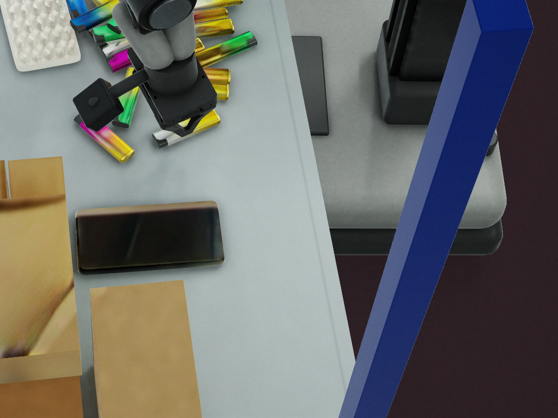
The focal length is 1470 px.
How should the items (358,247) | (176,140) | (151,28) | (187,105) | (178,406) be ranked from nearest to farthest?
(178,406)
(151,28)
(187,105)
(176,140)
(358,247)

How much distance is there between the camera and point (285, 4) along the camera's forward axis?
251.4 cm

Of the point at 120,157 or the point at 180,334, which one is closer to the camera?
the point at 180,334

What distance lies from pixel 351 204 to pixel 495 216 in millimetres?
238

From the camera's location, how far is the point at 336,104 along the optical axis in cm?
241.5

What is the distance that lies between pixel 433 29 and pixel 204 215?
728mm

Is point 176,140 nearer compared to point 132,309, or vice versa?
point 132,309

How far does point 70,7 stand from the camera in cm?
177.4

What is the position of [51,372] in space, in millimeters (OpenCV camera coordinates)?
(-215, 154, 1391)

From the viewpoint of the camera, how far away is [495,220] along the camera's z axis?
237.4 centimetres

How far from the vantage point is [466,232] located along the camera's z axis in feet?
7.912

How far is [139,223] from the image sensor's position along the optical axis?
1628mm

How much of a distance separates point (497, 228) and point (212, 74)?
830 mm

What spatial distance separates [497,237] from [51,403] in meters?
1.185

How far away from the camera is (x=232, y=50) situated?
1.765 metres

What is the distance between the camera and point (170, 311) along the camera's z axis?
139.9cm

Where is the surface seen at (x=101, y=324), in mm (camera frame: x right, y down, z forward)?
(-167, 109, 1385)
